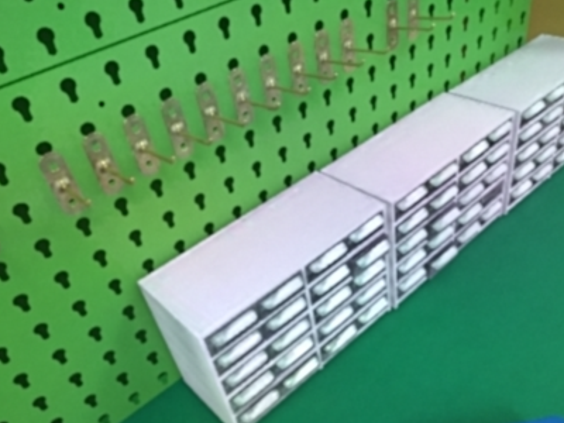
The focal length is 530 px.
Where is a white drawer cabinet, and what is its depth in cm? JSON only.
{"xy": [327, 271], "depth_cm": 73.3}
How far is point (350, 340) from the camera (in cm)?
85.7
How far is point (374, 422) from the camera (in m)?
0.749
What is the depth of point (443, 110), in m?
0.945
